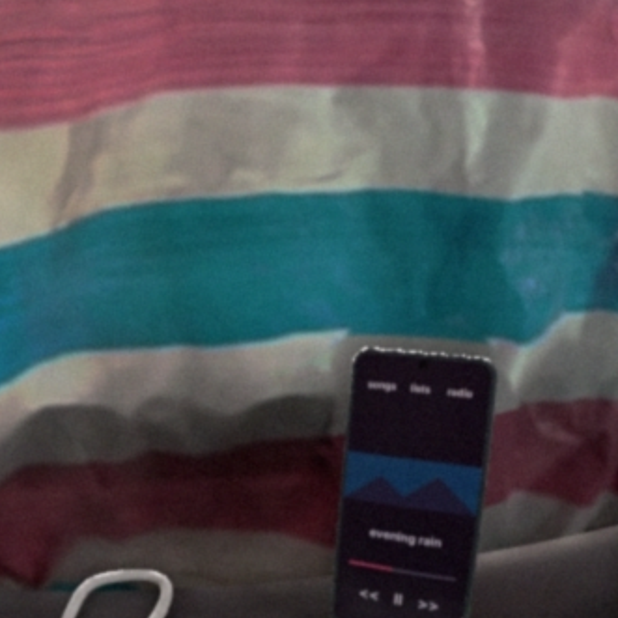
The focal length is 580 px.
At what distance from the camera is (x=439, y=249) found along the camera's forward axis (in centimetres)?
29.9

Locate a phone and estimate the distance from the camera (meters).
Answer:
(419, 581), 0.270 meters

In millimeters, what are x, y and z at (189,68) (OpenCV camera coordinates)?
(-64, -124, 277)

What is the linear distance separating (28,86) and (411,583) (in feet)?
1.031

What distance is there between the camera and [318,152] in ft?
0.968

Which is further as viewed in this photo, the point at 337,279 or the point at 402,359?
the point at 337,279

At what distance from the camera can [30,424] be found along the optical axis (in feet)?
0.986

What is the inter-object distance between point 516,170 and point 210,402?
206mm

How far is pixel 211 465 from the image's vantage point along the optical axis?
321 millimetres

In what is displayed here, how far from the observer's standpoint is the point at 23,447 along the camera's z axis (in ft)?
0.990

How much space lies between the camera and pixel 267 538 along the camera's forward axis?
0.345 meters

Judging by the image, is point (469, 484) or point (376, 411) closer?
point (469, 484)

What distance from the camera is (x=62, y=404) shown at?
0.303 metres

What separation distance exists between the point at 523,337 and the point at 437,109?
0.446ft

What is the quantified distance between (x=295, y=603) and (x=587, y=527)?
8.55 inches

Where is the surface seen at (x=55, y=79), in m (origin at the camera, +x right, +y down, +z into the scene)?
(-0.126, -0.113, 0.251)

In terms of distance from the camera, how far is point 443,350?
0.315 metres

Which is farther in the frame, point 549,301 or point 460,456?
point 549,301
